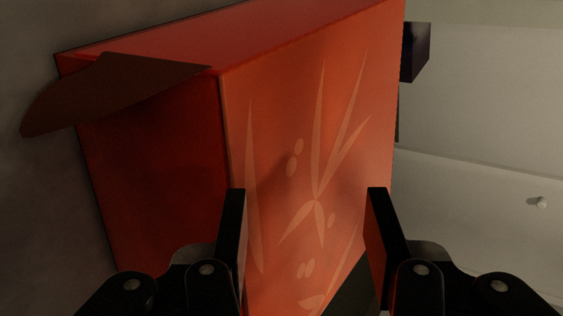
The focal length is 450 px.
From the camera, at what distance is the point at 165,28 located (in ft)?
0.83

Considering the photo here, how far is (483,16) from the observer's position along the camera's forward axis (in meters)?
1.70

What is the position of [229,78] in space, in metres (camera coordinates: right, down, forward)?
(-0.020, -0.030, 0.173)

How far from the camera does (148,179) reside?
222 mm

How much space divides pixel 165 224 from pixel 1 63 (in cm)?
10.4

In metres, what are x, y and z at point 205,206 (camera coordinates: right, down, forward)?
(-0.035, 0.022, 0.207)

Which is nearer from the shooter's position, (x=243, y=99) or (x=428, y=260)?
(x=428, y=260)

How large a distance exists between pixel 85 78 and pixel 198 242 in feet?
0.30

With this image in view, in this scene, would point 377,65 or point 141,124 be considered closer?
point 141,124

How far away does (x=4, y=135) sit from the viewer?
209mm

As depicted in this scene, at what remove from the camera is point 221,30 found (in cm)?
23.6

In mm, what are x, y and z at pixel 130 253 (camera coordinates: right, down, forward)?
(-88, 55, 264)

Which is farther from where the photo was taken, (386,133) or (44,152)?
(386,133)

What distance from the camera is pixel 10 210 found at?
0.22 meters

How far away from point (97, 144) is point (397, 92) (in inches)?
8.92

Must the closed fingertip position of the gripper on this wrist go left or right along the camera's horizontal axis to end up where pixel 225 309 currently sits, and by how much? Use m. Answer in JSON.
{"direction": "left", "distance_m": 0.021}

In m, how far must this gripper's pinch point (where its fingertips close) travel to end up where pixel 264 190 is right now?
0.05

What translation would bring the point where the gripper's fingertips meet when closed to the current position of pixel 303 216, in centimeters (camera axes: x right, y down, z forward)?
(0.4, 1.3, 9.0)

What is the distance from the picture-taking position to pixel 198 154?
0.19 meters

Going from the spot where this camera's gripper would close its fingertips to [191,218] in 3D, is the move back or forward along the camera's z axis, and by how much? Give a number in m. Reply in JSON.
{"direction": "forward", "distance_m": 0.050}

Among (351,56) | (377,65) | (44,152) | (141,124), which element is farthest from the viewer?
(377,65)

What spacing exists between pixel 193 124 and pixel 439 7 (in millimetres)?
1801

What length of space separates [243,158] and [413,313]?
0.10 m

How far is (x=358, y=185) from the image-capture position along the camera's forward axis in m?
0.32

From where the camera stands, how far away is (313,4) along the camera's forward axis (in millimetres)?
293

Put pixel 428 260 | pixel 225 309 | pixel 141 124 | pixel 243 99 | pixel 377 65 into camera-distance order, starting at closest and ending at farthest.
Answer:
pixel 225 309
pixel 428 260
pixel 243 99
pixel 141 124
pixel 377 65

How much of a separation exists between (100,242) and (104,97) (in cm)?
11.9
